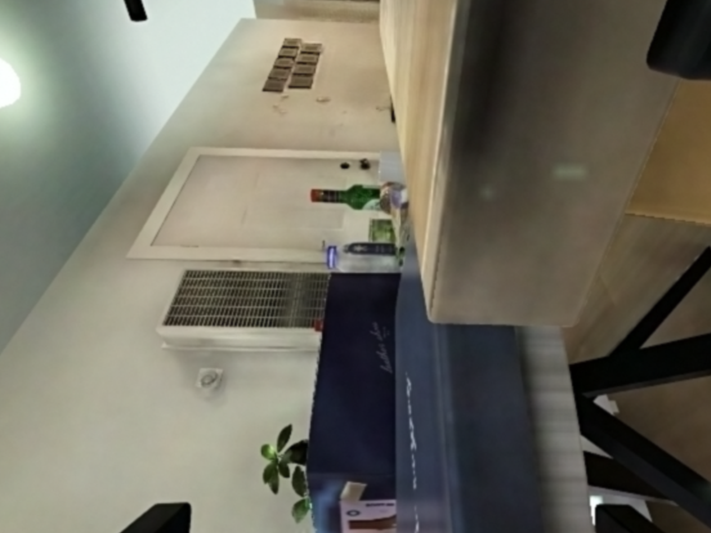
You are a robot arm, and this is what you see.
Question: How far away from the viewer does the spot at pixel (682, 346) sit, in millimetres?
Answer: about 556mm

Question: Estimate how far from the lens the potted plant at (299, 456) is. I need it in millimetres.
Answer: about 1230mm

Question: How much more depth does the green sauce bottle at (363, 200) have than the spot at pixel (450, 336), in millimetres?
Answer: about 610mm

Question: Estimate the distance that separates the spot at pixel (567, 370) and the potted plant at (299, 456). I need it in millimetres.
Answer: about 1232mm

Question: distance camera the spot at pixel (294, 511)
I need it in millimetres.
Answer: about 1190mm

